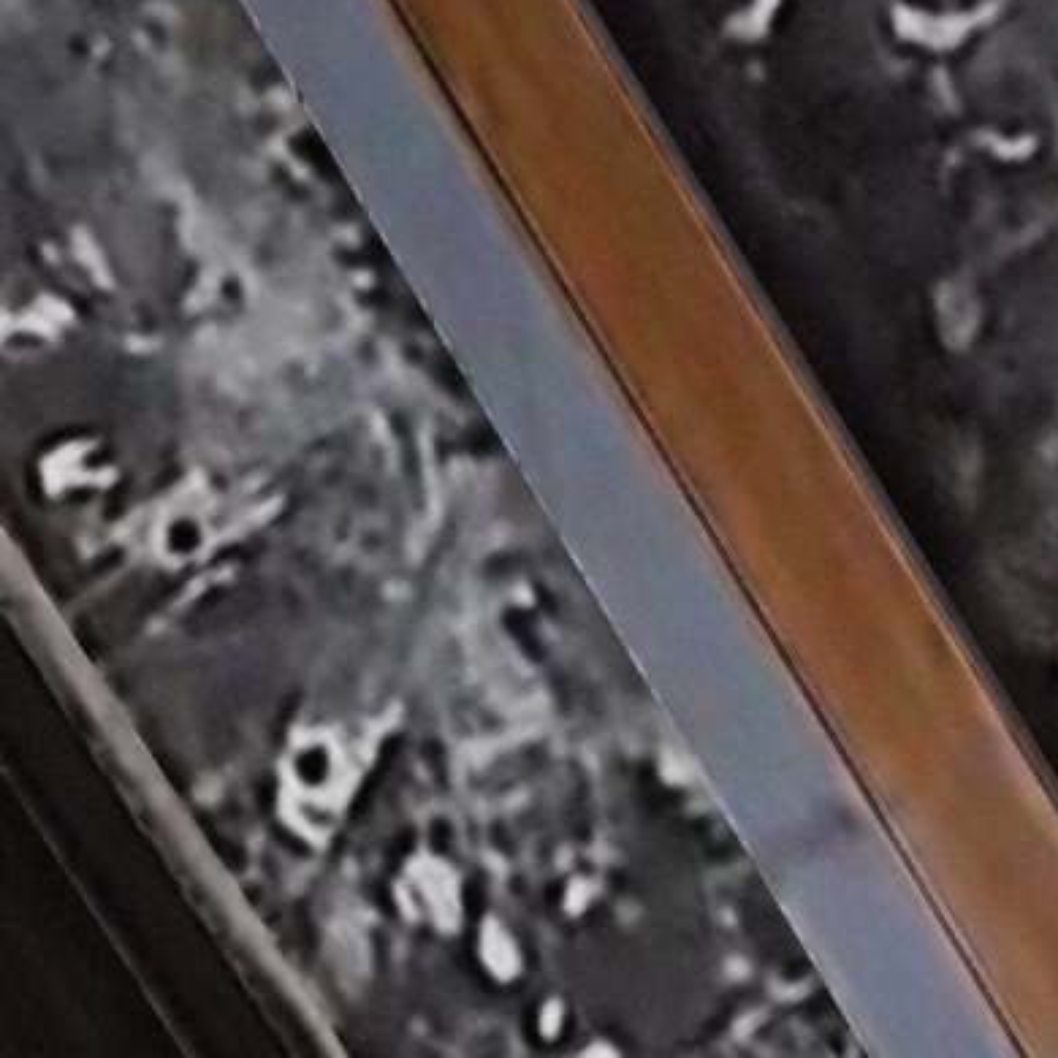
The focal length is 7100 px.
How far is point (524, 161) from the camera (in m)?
0.774
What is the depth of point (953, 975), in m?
0.762
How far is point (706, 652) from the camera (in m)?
0.767
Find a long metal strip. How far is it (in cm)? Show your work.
Position in the image: (850, 741)
Edges: (356, 195), (612, 40)
Apparent span = sqrt((612 - 356)^2 + (195 - 40)^2) = 299 px
Actual span: about 3.3 cm
Depth = focal length * actual span / apparent span = 7100 * 3.3 / 299 = 78.4 cm
